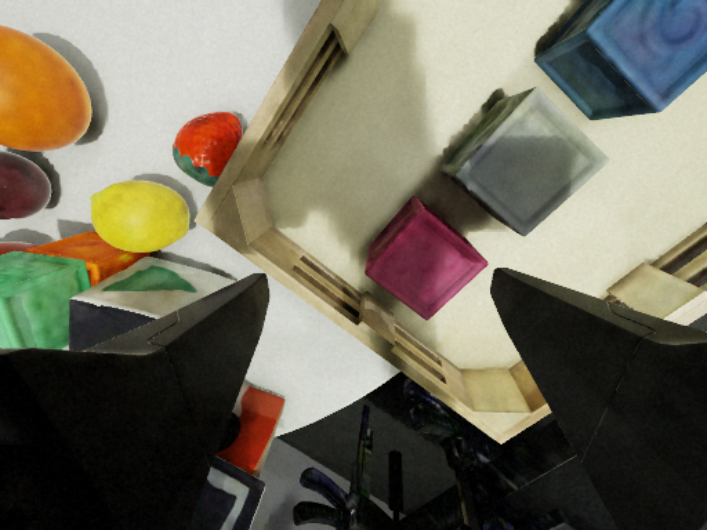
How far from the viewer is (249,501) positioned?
22.5 cm

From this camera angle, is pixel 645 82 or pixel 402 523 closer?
pixel 645 82

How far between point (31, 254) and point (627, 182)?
1.361ft

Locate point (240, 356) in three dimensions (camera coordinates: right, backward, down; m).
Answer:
(-0.032, -0.087, 0.026)

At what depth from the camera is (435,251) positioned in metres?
0.18

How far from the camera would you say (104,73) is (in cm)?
21.9

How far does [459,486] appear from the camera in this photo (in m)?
0.32

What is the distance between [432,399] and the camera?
356mm

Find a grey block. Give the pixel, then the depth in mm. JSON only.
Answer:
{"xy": [537, 145], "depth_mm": 156}

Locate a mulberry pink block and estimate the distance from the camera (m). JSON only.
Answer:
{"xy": [435, 250], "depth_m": 0.184}

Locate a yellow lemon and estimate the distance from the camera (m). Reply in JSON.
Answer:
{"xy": [129, 209], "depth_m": 0.203}

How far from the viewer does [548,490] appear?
0.935 ft

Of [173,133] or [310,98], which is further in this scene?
[173,133]

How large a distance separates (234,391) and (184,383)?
0.02 m

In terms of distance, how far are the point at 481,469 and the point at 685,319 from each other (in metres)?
0.23

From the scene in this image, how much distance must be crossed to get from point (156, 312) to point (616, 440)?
0.23 m

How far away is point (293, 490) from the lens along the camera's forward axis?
1.27m

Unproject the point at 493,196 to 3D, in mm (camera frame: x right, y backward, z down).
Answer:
(77, -168, -38)

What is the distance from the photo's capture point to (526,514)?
0.30m

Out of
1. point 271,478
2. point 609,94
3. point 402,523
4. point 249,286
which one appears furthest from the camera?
point 271,478
